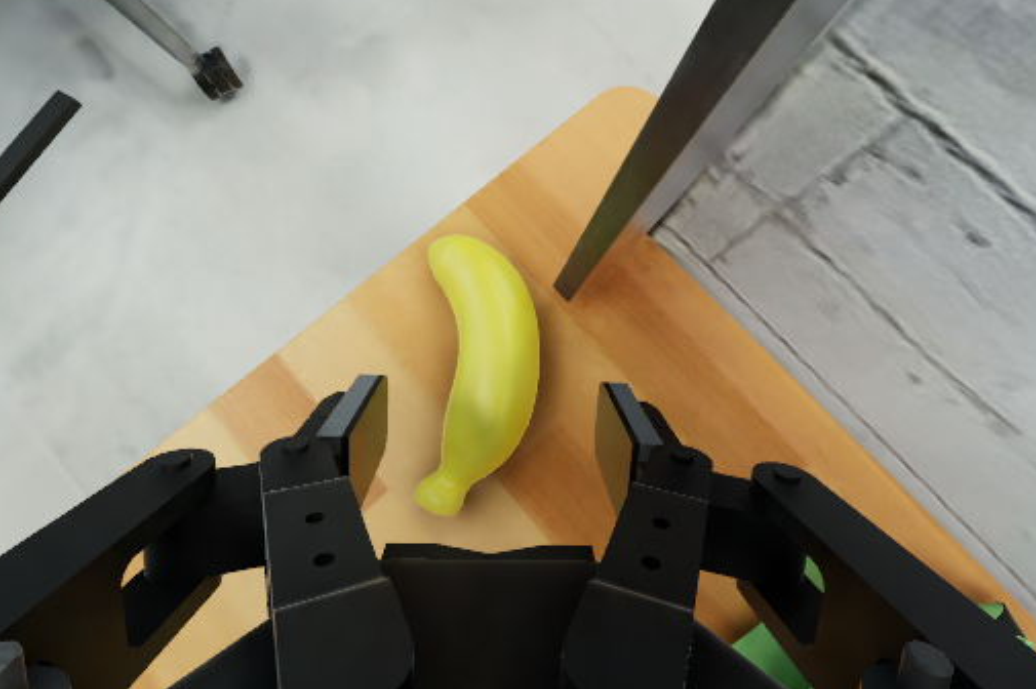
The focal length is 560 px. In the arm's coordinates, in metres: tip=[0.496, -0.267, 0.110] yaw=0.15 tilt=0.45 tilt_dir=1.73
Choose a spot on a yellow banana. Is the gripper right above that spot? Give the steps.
Yellow banana: pixel (491, 290)
Spot straight below the gripper: (492, 416)
Offset right in the image ≈ -0.002 m
Offset up in the image ≈ 0.041 m
Image right, in the arm's axes = (cos(yaw), sin(yaw)) = (cos(0.15), sin(0.15)) = (0.989, 0.149)
Image up, in the arm's axes = (-sin(yaw), cos(yaw)) = (-0.149, 0.989)
Move = offset right * image right + offset up * image up = -0.002 * (0.989, 0.149) + 0.041 * (-0.149, 0.989) = (-0.008, 0.040) m
New position = tip + move = (0.496, -0.267) + (-0.008, 0.040) = (0.488, -0.227) m
Length of the move = sqrt((-0.008)^2 + 0.040^2) = 0.041 m
Lined up (within 0.02 m)? 0.041 >= 0.02, so no
